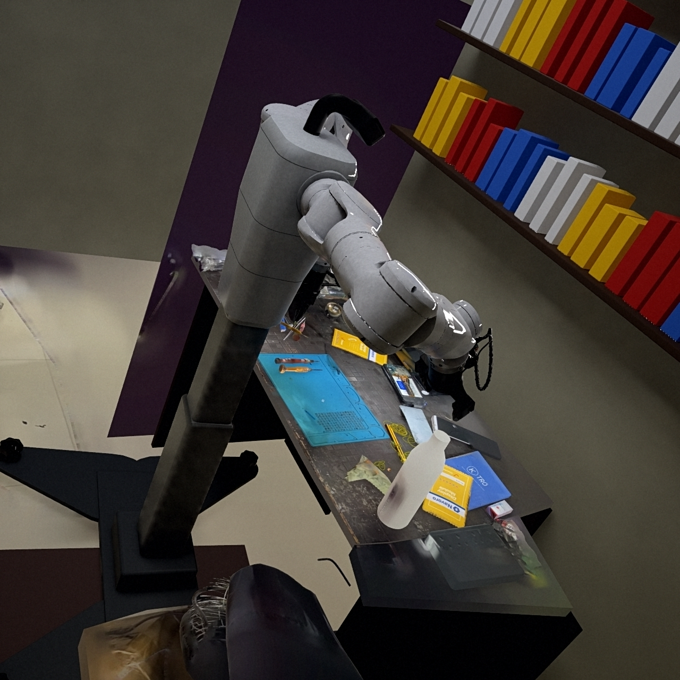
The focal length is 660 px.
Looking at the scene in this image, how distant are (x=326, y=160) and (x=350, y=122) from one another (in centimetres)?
12.1

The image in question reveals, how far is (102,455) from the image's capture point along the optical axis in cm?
213.0

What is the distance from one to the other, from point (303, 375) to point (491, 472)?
1.713ft

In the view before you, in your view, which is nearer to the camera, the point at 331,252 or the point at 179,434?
the point at 331,252

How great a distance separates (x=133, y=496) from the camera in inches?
80.27

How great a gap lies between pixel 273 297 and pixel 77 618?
99.6 cm

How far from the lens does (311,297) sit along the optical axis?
5.727 ft

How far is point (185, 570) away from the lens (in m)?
1.808

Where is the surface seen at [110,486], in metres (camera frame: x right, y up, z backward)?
(-0.712, -0.455, -2.036)

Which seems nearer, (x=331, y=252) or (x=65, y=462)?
(x=331, y=252)

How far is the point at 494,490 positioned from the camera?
61.52 inches

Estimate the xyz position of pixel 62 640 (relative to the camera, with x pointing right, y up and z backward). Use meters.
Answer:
(-0.678, -0.735, -1.607)

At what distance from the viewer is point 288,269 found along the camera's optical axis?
133.6cm

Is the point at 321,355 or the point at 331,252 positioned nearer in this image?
the point at 331,252

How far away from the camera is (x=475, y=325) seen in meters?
1.206

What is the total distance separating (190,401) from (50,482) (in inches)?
27.03

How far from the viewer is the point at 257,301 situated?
1.372m
